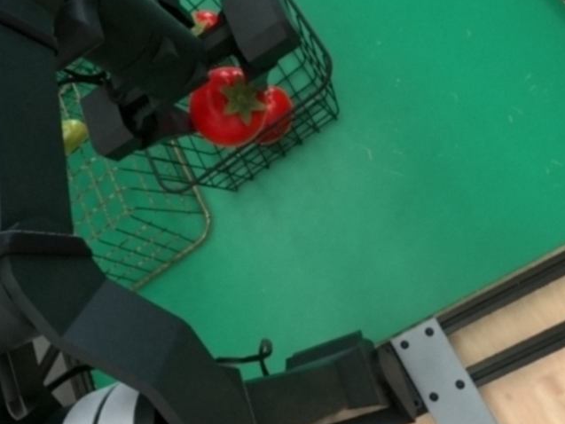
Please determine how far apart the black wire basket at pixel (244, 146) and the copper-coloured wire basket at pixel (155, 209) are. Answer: 5.8 inches.
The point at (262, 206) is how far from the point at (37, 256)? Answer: 19.0 inches.
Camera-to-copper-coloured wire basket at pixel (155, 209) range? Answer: 23.6 inches.
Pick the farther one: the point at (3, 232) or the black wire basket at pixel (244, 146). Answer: The black wire basket at pixel (244, 146).
